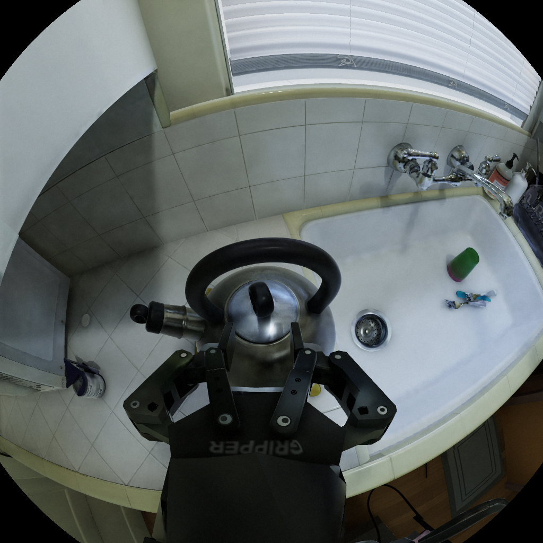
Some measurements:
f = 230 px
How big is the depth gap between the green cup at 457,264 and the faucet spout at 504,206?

Approximately 0.294 m

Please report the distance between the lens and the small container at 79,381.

Approximately 0.294 m

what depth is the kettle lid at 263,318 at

Approximately 0.223 m

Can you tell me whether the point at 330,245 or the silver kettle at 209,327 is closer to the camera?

The silver kettle at 209,327

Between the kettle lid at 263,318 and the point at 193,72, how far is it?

Approximately 0.332 m

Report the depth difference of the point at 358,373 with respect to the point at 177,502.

Approximately 0.076 m

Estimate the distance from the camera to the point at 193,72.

Approximately 0.215 m

